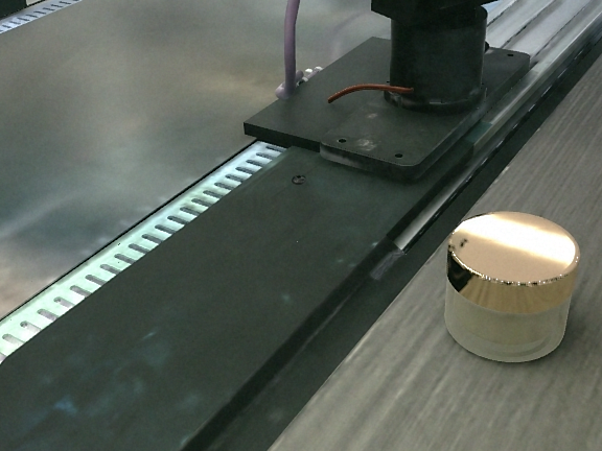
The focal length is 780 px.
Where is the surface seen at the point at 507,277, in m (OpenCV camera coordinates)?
(0.085, 0.021, 0.326)

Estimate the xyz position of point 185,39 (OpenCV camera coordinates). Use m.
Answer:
(-0.104, -0.168, 0.704)

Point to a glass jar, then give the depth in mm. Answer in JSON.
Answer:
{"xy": [526, 342], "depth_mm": 340}

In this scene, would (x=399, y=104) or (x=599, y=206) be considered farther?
(x=399, y=104)

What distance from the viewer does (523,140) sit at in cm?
54.5

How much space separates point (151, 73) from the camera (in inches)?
25.25

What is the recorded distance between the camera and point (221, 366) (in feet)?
1.157

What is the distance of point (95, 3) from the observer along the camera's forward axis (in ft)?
2.632

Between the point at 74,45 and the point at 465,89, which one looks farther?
the point at 74,45

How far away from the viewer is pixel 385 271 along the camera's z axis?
0.429 metres

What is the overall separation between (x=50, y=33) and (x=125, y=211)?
343 millimetres

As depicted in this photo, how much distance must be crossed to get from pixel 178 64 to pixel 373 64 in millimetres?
166

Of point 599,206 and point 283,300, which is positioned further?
point 599,206

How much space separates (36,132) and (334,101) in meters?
0.217

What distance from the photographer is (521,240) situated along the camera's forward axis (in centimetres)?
34.6

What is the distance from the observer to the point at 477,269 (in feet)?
1.085

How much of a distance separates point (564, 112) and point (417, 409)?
0.300 m

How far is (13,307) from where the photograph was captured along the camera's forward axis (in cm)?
39.6
